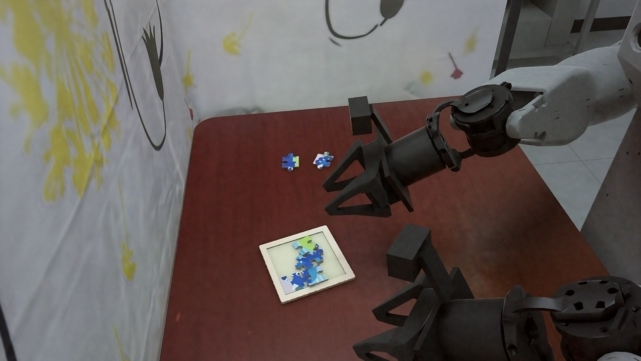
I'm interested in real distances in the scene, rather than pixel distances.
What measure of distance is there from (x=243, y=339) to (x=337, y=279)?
148 mm

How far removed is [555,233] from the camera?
0.722 meters

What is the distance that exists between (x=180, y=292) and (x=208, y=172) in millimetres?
256

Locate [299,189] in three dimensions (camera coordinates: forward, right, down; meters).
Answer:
(0.815, -0.035, 0.015)

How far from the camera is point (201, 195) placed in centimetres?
80.9

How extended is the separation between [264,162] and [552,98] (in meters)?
0.494

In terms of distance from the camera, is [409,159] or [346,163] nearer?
[409,159]

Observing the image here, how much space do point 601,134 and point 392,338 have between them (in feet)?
7.042

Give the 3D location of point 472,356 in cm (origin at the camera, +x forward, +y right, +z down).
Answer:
(38.2, 12.1, 14.0)

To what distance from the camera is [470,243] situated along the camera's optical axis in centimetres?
71.2

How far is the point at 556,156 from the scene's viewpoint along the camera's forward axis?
6.707ft

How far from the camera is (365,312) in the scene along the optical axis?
628mm

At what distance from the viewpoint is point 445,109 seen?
98.9 cm

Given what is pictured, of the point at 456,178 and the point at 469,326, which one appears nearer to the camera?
the point at 469,326

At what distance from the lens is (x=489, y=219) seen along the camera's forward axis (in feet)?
2.456

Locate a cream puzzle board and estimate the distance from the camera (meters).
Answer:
(333, 259), 0.691 meters

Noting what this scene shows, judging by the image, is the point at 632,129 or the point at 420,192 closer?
the point at 632,129

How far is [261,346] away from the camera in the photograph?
59.5cm
